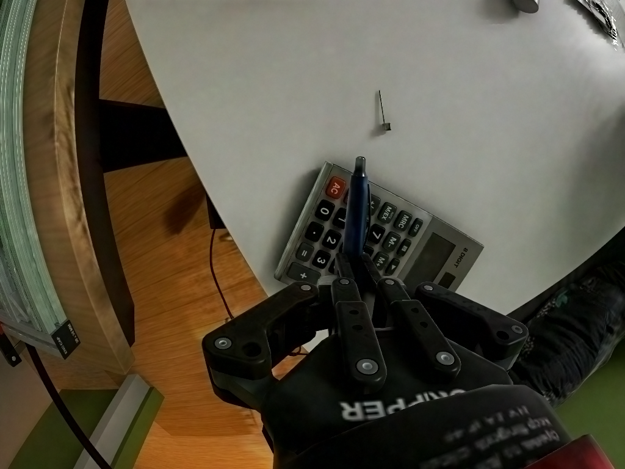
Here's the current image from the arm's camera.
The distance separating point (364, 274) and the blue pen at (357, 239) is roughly 2.2 centimetres.
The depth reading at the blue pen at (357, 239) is 15.7 centimetres.
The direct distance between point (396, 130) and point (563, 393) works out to 74.4 centimetres.
